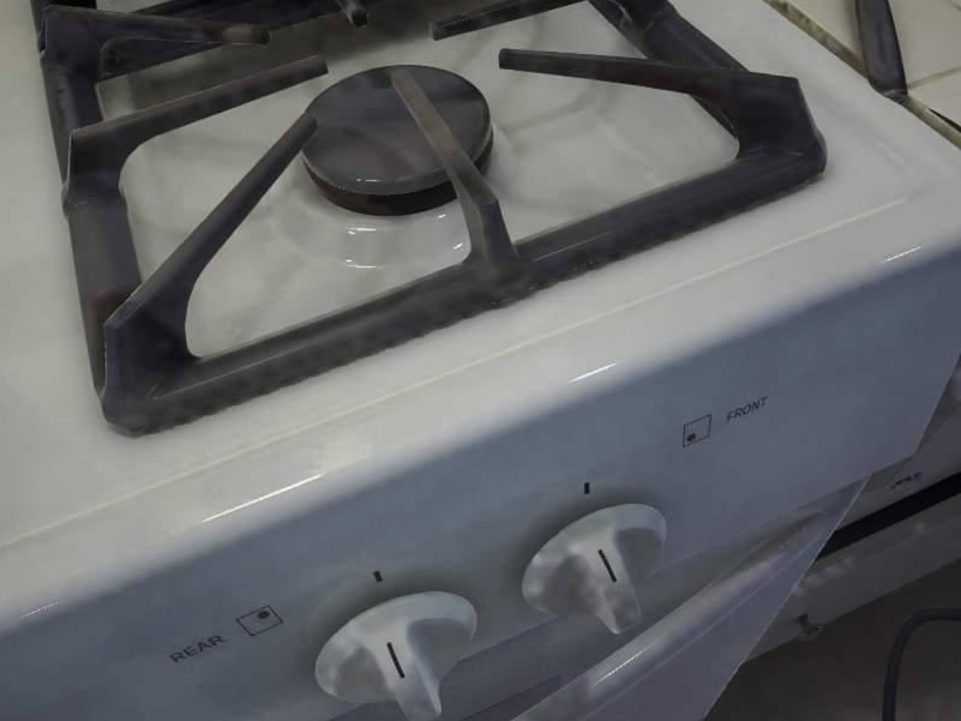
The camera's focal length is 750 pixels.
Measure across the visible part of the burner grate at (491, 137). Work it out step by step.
Real size ~ 26.2 cm
Opposite edges: (67, 223), (794, 77)
Size in pixels = sqrt((794 - 67)**2 + (223 - 77)**2) = 742 px
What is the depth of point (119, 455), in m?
0.226
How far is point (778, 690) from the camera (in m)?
1.043
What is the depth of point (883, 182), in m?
0.271
